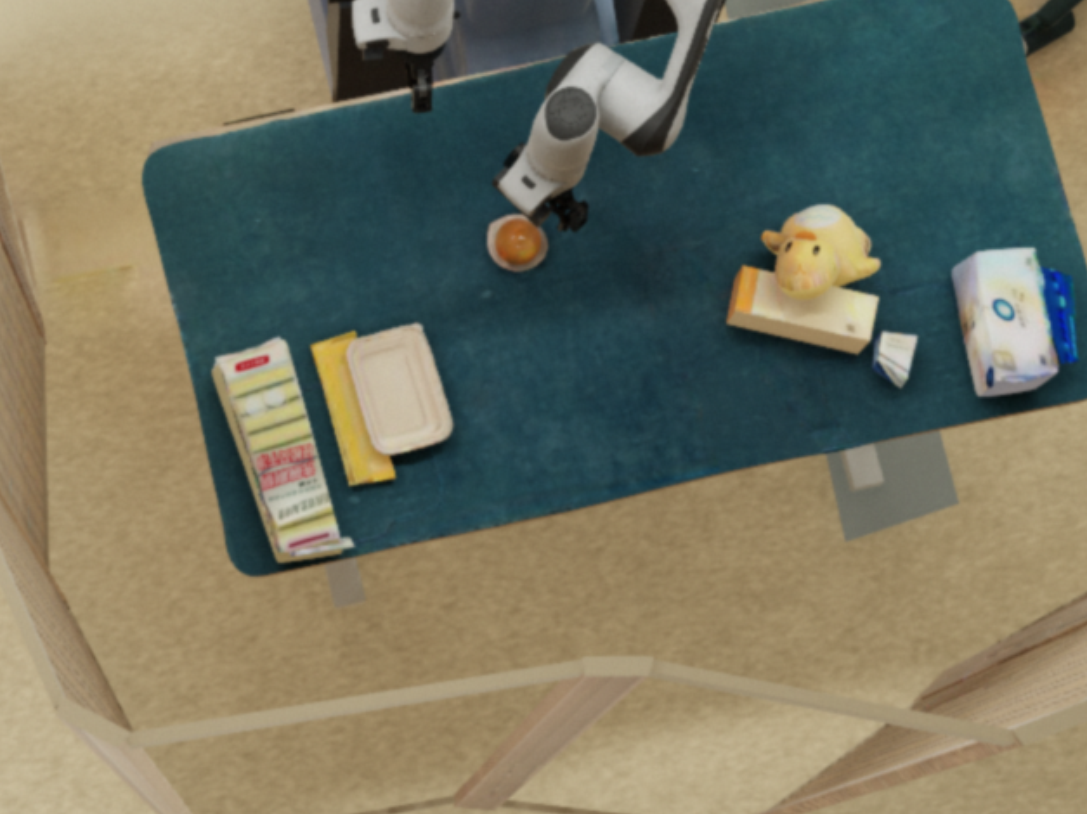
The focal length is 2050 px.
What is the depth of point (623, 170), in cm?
318.8
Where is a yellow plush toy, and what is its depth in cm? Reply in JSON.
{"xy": [807, 269], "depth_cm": 301.8}
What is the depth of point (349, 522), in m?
3.092
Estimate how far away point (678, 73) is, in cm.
272.4
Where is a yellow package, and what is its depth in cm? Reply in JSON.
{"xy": [357, 442], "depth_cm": 309.5}
